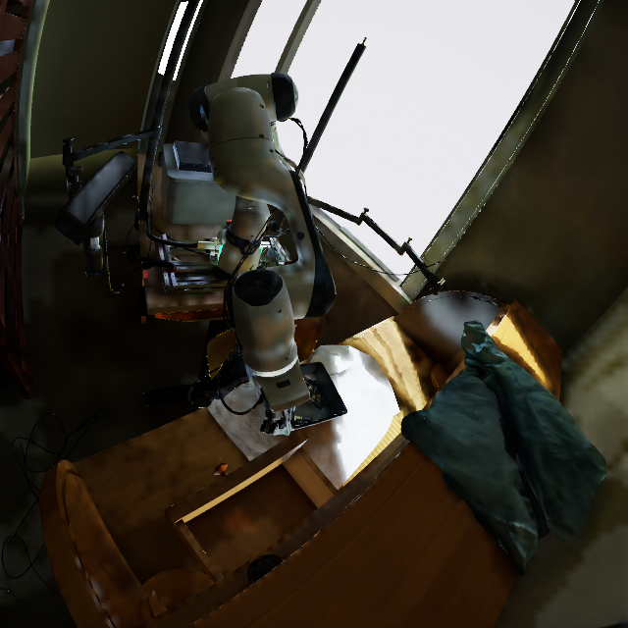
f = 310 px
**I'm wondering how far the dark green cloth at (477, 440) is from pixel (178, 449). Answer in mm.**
From pixel (178, 449) to the dark green cloth at (477, 440) it is 586 millimetres.

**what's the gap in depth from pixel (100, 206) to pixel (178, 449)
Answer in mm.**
Pixel (178, 449) is more remote from the camera than pixel (100, 206) by 336 millimetres.

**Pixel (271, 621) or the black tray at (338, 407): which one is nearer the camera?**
Of the two, pixel (271, 621) and the black tray at (338, 407), the one nearest the camera is pixel (271, 621).

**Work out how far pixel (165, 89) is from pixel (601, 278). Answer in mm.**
The Euclidean distance from pixel (165, 89) to pixel (601, 278) measures 1569 millimetres.

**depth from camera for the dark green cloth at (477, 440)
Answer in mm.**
The estimated depth of the dark green cloth at (477, 440) from the camera is 347 millimetres.

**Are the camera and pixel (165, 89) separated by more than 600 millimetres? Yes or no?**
yes

